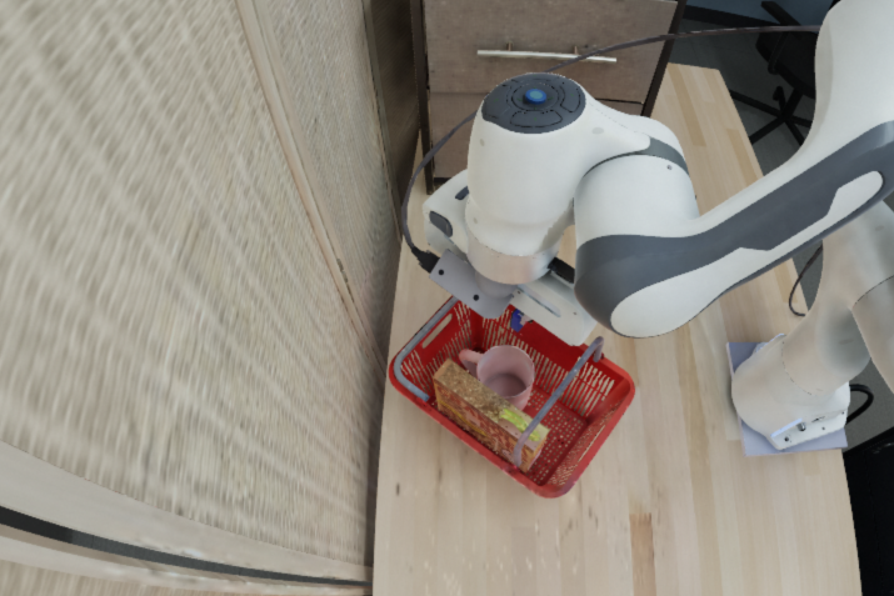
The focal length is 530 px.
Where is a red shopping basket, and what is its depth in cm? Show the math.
Position in the image: (560, 356)
Endpoints: (431, 316), (604, 442)
Size in the image = sqrt((604 - 431)**2 + (442 - 316)**2) = 214 px
Real size ~ 27.6 cm
Distance = focal length * real size / size in the image = 530 * 27.6 / 214 = 68.4 cm
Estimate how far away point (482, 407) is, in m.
0.665
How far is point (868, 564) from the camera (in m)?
0.912
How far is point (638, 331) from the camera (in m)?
0.364
